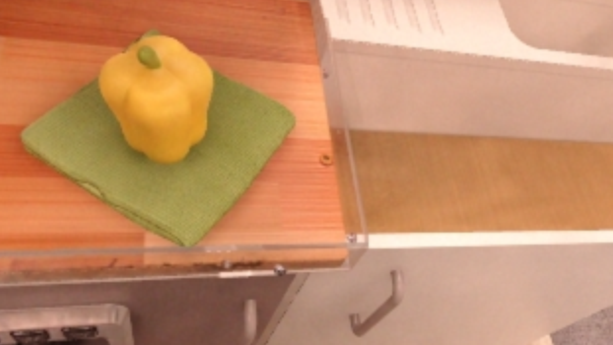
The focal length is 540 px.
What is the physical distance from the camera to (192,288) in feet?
1.20

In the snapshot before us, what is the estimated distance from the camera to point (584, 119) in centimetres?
46.9

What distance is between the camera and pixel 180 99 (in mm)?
255

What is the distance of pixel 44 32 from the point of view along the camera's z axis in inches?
12.92

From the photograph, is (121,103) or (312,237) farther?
(312,237)

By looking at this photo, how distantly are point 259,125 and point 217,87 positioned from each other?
0.115 feet

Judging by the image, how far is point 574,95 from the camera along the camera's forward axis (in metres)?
0.43

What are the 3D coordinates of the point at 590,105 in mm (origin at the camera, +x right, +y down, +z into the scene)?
(249, -59, 450)

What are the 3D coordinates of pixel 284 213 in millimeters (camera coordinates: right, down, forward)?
(-11, 23, 300)

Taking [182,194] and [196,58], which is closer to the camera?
[196,58]

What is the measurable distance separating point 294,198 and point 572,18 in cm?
35.2

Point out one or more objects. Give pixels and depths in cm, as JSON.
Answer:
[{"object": "white cabinet", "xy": [472, 273], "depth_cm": 47.2}, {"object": "yellow pepper", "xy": [172, 83], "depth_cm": 25.5}]

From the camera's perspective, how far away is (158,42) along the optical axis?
0.26m

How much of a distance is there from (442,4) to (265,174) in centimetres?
19.9

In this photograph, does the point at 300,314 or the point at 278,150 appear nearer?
the point at 278,150

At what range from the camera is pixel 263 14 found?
0.38 metres

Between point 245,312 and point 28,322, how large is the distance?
13.7 centimetres

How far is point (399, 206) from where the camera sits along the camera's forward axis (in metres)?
0.42
